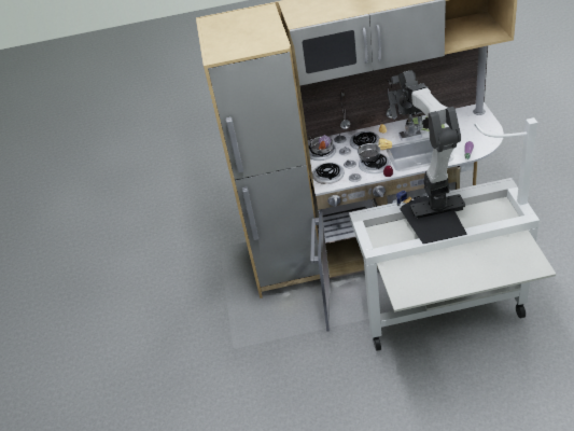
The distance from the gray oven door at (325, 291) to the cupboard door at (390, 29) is 1.08 m.
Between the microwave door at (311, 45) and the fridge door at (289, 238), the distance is 0.85 m.
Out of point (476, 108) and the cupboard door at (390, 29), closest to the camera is the cupboard door at (390, 29).
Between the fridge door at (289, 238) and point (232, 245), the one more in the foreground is the fridge door at (289, 238).
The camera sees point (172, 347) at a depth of 3.05 m.
